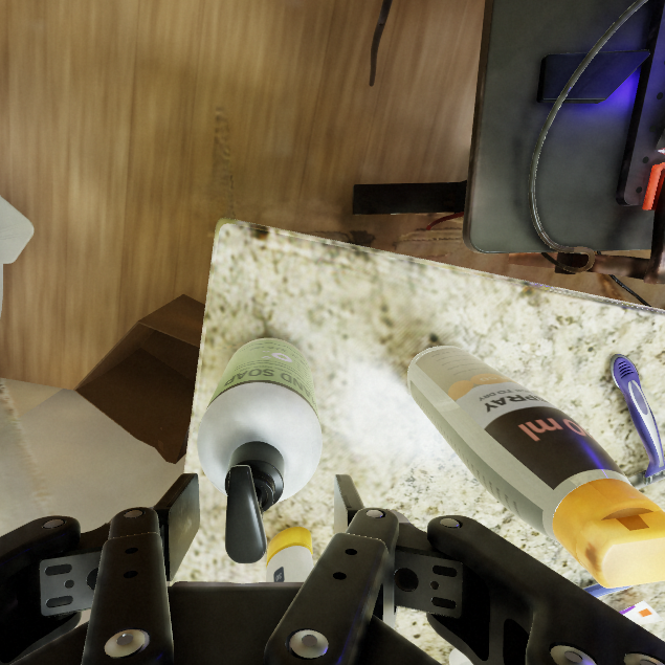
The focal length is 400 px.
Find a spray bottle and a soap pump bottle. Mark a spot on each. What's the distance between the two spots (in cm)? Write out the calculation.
Spray bottle: at (557, 458), depth ≈ 16.0 cm
Soap pump bottle: at (261, 368), depth ≈ 22.9 cm
Gap in the image plane ≈ 13.0 cm
Depth gap = 22.9 - 16.0 = 6.9 cm
Total distance = sqrt(gap in the image plane^2 + depth gap^2) = sqrt(13.0^2 + 6.9^2) = 14.7 cm
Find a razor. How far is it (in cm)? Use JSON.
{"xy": [629, 383], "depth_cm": 30.7}
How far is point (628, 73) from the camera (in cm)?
34.5
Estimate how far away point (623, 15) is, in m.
0.30
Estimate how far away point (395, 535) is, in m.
0.10
